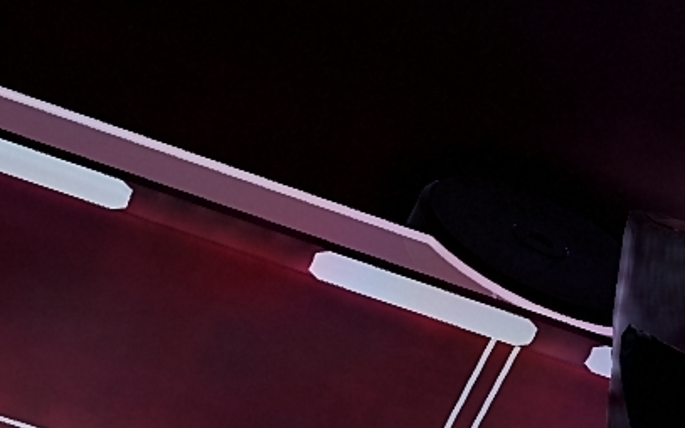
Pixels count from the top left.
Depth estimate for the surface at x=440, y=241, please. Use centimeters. About 19.2 cm.
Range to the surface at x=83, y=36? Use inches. About 8.1 in.
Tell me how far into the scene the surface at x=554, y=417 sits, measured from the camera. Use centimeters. About 18.3 cm.
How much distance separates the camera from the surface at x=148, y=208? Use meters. About 0.167 m.
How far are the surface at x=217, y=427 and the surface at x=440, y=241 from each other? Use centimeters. About 3.8 cm.
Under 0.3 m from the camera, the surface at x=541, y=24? Yes.
